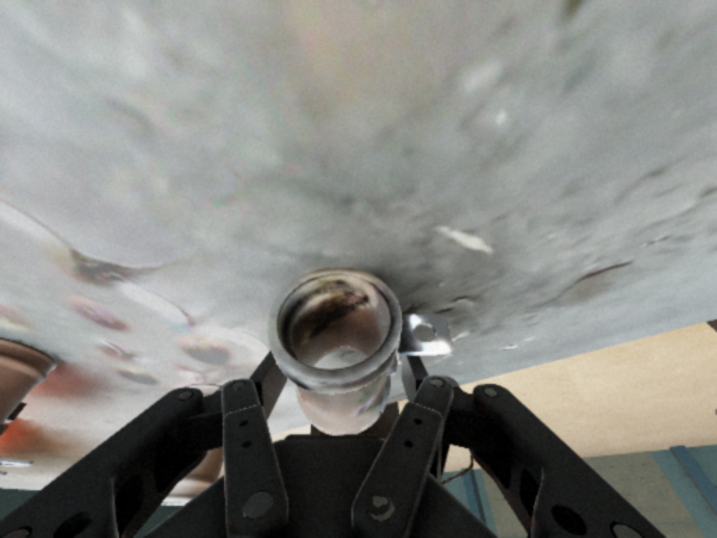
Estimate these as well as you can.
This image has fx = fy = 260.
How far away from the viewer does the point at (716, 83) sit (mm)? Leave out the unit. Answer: 76
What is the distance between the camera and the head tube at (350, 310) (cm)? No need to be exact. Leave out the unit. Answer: 14
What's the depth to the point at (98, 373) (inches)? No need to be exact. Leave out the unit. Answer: 9
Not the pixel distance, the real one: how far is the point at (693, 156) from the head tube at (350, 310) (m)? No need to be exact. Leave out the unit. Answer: 0.15
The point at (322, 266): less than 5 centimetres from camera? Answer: no
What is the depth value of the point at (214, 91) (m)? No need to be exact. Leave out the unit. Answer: 0.08
